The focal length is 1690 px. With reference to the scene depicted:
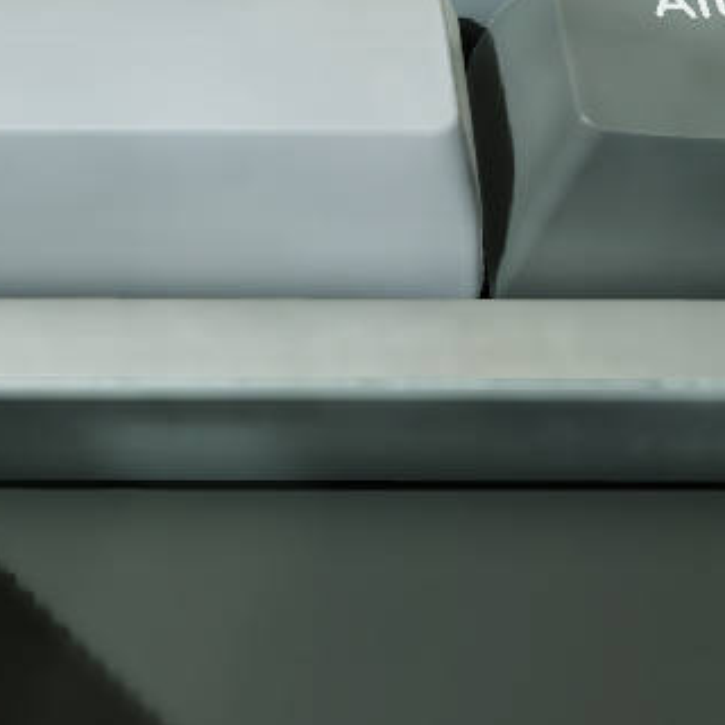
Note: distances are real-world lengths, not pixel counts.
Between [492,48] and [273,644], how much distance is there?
0.132 feet

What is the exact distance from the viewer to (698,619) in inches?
4.43

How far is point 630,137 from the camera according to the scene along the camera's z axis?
9.6 centimetres

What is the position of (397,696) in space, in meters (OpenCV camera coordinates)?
(0.002, 0.020, 0.108)

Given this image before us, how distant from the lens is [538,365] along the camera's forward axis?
10.1 centimetres

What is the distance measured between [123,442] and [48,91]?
0.023m

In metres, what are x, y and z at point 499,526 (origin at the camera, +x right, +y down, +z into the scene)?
(0.009, 0.011, 0.114)

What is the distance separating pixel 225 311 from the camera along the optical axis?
0.101 m

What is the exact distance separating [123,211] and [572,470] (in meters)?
0.035

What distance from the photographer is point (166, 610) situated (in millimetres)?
109

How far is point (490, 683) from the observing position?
0.357ft

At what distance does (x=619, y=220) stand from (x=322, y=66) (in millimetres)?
20

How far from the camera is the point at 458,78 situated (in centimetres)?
9.9

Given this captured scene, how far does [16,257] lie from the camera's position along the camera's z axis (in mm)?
99

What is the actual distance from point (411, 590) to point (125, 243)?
30 mm

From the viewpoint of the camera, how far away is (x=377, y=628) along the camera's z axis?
110 mm

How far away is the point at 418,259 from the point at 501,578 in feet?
0.077

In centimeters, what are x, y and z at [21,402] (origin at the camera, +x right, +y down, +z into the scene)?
(-2.0, 0.2, 9.8)
